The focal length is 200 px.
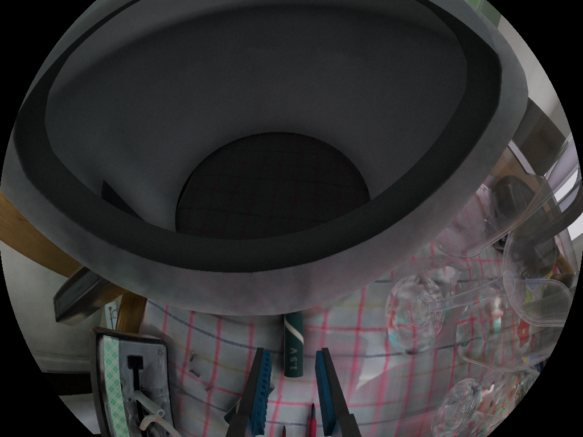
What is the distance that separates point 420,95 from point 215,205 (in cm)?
19.9

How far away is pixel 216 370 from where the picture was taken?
0.378 feet

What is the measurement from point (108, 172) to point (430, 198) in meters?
0.16

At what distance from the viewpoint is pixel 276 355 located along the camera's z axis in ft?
0.41

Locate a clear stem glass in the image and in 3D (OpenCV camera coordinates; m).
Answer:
(411, 325), at (0.094, 0.084, 0.123)

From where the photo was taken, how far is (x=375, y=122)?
16.4cm

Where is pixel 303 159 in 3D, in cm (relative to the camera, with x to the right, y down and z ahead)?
(1.4, -6.6, 21.8)

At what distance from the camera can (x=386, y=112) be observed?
14.6cm

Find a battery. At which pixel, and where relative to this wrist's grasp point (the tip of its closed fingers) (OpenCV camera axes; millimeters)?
(296, 357), offset (3, 10, 15)

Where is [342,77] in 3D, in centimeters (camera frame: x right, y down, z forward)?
(5.0, -13.9, 16.2)

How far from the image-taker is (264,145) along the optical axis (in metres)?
0.23

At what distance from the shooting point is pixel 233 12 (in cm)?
11.1

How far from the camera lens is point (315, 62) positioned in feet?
0.53

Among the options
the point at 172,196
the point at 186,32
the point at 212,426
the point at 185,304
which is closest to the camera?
the point at 185,304

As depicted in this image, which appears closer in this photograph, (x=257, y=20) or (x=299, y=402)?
(x=299, y=402)

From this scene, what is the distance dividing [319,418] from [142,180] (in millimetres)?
238

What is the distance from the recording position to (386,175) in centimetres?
17.0

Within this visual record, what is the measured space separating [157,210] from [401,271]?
0.742 feet

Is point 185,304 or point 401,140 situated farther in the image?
point 401,140
